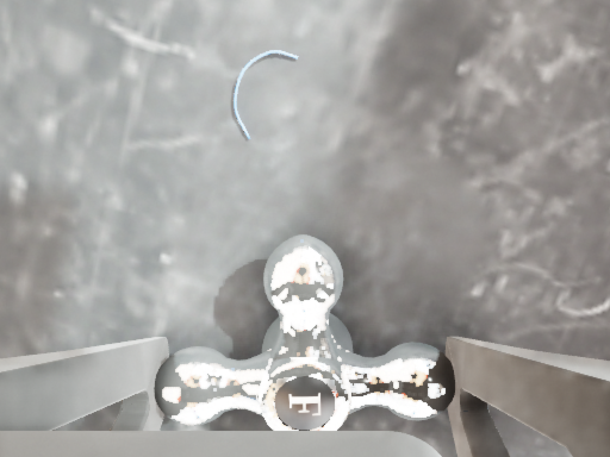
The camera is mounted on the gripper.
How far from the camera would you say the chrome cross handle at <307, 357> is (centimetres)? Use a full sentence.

The chrome cross handle at <307, 357> is at a depth of 10.8 cm.

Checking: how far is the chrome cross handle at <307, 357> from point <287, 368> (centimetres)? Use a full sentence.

The real-world distance between the chrome cross handle at <307, 357> and point <287, 368> is approximately 0.5 cm.

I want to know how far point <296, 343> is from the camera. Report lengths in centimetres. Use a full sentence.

Along the camera's viewing axis, point <296, 343> is 10.9 cm out.

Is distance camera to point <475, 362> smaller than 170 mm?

yep

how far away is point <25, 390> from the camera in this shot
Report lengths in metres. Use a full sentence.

Along the camera's viewing axis, point <25, 390> is 0.070 m out.

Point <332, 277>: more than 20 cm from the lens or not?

nope

